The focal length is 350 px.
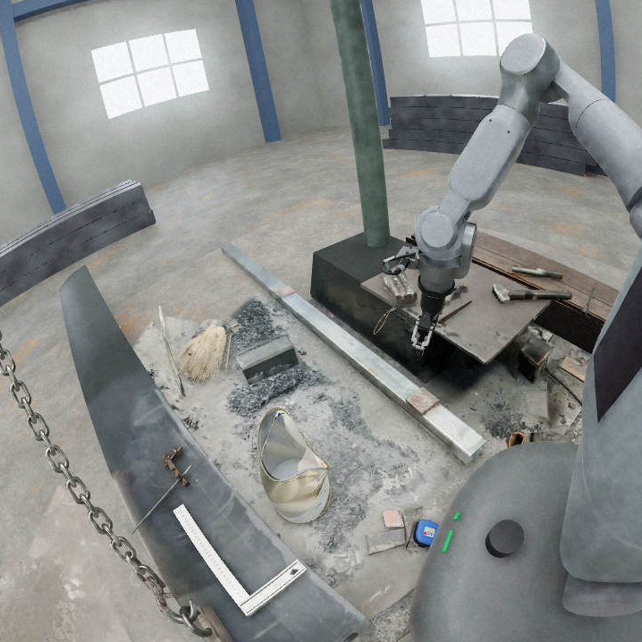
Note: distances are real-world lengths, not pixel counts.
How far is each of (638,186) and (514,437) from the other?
76.0 cm

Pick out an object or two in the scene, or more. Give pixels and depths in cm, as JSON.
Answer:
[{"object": "try square", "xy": [192, 528], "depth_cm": 52.1}, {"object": "long metal beam", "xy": [349, 349], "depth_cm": 119.0}, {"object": "chain", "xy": [160, 598], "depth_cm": 35.8}, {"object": "hammer", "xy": [503, 295], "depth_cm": 94.5}, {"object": "yellowish open container", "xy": [308, 491], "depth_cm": 70.4}]

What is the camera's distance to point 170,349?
1.411 m

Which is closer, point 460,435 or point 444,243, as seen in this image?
point 444,243

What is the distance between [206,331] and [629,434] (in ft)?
4.712

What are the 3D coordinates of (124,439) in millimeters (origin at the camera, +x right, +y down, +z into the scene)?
(-480, 292, 727)

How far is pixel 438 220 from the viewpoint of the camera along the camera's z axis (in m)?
0.511

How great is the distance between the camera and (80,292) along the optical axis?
1.465 metres

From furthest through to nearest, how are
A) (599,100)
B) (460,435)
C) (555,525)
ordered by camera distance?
(460,435) → (555,525) → (599,100)

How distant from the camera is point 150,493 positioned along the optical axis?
1.988 ft

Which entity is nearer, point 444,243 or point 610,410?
point 610,410

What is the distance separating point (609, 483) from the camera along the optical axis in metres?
0.164

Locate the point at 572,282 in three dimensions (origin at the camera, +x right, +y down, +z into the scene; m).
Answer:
(1.068, -0.164, 1.204)

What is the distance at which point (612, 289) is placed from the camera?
1.117 meters

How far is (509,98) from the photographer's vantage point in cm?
42.1

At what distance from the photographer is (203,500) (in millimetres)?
574

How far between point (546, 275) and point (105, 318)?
176.1 centimetres

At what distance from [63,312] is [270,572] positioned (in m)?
1.624
